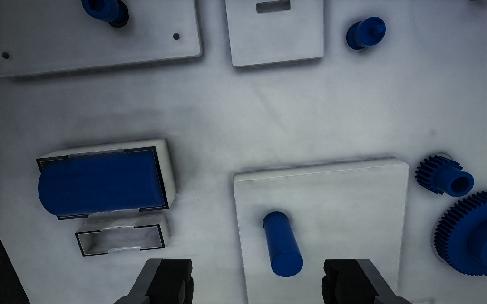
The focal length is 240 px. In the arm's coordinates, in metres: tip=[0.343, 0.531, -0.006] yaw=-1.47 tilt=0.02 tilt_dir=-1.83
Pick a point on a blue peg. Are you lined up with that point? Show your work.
Blue peg: pixel (278, 229)
Going straight down, the gripper lands at: (250, 195)
Error right in the image ≈ 0.015 m
Error up in the image ≈ -0.012 m
Image right, in the arm's axes = (cos(yaw), sin(yaw)) = (cos(-1.47), sin(-1.47)) = (0.101, -0.995)
Image up, in the arm's axes = (-sin(yaw), cos(yaw)) = (0.995, 0.101)
Move = error right × image right + error up × image up = 0.015 × (0.101, -0.995) + (-0.012) × (0.995, 0.101) = (-0.010, -0.016) m
Target = tip + move = (0.343, 0.531) + (-0.010, -0.016) = (0.333, 0.515) m
Length of the move = √((-0.010)² + (-0.016)²) = 0.019 m
Lined up (within 0.02 m)? 0.019 < 0.02, so yes
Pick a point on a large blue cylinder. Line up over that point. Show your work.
Large blue cylinder: pixel (76, 181)
Going straight down, the gripper lands at: (250, 195)
Error right in the image ≈ -0.090 m
Error up in the image ≈ 0.019 m
Image right, in the arm's axes = (cos(yaw), sin(yaw)) = (cos(-1.47), sin(-1.47)) = (0.101, -0.995)
Image up, in the arm's axes = (-sin(yaw), cos(yaw)) = (0.995, 0.101)
Move = error right × image right + error up × image up = -0.090 × (0.101, -0.995) + 0.019 × (0.995, 0.101) = (0.010, 0.091) m
Target = tip + move = (0.343, 0.531) + (0.010, 0.091) = (0.353, 0.622) m
Length of the move = √(0.010² + 0.091²) = 0.092 m
Lined up before moving (within 0.02 m)? 0.092 ≥ 0.02, so no
